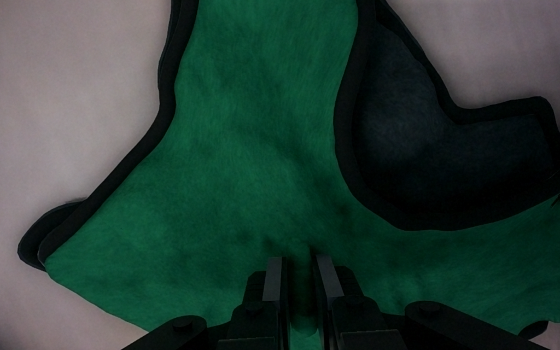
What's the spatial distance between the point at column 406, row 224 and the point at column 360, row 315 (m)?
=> approx. 0.061 m
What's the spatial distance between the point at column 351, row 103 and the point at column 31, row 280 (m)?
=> approx. 0.168 m
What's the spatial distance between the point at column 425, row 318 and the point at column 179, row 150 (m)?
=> approx. 0.107 m
